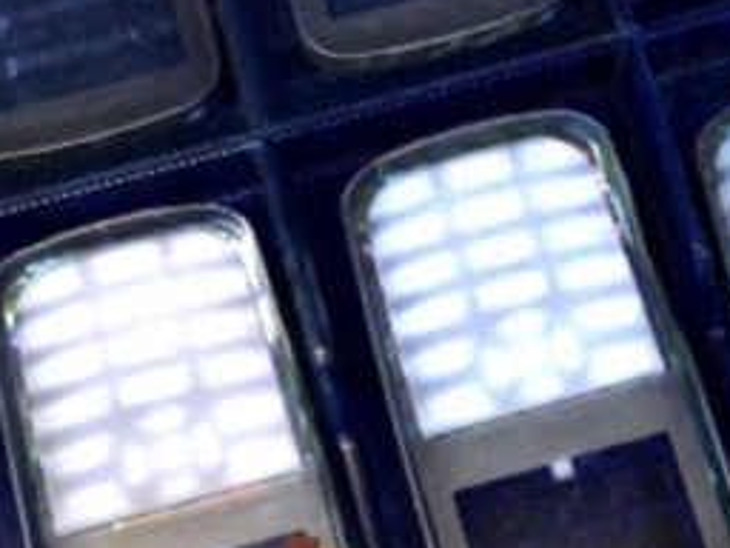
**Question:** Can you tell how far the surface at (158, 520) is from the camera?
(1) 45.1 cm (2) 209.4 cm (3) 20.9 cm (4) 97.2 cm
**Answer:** 3

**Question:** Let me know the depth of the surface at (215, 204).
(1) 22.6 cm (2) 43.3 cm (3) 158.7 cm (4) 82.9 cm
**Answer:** 1

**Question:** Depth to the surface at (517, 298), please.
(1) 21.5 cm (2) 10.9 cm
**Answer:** 1

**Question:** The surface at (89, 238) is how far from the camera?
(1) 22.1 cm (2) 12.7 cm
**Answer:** 1

